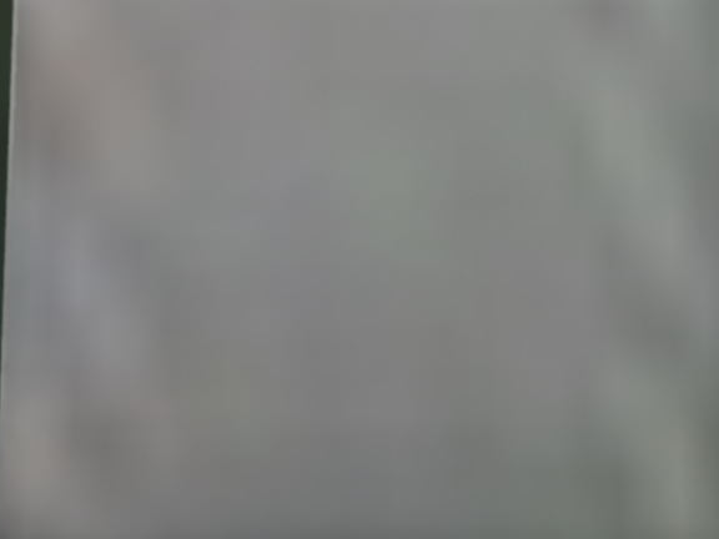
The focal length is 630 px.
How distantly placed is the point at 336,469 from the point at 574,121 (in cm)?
4.3

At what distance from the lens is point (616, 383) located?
0.207 ft

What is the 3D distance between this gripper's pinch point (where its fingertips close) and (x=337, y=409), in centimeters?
4.1

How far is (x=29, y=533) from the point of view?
0.198 ft

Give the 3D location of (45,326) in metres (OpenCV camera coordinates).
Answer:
(-0.032, 0.006, 0.062)

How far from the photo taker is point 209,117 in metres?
0.064

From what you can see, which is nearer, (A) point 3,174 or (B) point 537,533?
(B) point 537,533

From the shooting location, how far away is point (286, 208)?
63 millimetres

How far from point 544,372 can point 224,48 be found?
4.6cm

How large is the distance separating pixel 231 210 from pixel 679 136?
0.151 ft

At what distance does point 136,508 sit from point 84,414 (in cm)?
1.1

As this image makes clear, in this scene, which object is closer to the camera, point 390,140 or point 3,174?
point 390,140

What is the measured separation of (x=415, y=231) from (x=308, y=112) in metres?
0.016

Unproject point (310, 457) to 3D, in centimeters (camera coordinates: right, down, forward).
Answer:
(-0.5, 1.9, 6.2)

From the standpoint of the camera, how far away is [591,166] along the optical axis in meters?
0.065

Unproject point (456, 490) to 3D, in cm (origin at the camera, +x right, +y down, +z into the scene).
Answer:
(0.9, 2.2, 6.2)

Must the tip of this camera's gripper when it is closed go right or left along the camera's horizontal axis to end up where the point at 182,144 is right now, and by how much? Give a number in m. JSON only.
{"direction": "left", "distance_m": 0.018}

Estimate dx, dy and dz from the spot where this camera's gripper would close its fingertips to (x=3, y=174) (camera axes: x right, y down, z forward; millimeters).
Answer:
(-65, -49, 13)

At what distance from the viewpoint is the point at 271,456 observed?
6.2 centimetres

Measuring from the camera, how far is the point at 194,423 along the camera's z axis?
0.202 feet

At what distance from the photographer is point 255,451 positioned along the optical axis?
6.2 centimetres

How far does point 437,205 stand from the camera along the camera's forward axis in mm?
64

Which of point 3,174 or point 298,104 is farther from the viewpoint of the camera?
point 3,174
